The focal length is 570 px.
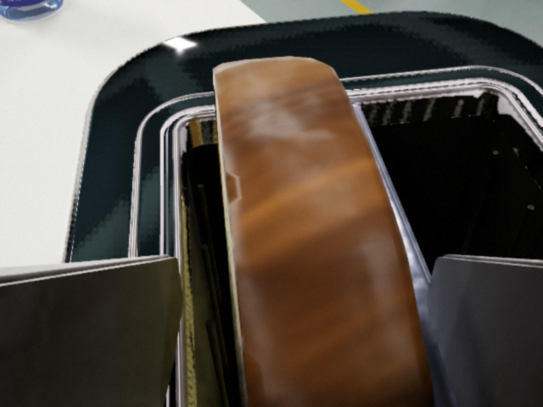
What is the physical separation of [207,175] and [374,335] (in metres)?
0.106

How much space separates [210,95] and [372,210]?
0.093 metres

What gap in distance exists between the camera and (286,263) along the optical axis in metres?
0.075

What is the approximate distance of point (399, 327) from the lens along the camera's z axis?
0.073 m

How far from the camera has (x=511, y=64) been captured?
17.3 cm

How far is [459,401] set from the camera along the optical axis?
8.9cm

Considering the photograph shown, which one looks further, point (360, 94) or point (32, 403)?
point (360, 94)

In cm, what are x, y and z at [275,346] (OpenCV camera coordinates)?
(0.0, 1.8, 7.2)

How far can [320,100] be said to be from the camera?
0.322 feet

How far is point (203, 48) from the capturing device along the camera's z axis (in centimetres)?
18.6

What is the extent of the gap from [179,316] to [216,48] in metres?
0.110

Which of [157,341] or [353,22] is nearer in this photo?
[157,341]

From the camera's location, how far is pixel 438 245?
0.686 ft

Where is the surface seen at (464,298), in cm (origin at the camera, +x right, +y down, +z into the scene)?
(2.9, 1.4, 8.5)

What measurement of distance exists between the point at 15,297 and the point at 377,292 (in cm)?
4.7

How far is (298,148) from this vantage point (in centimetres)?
8.8

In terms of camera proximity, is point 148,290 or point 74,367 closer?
point 74,367
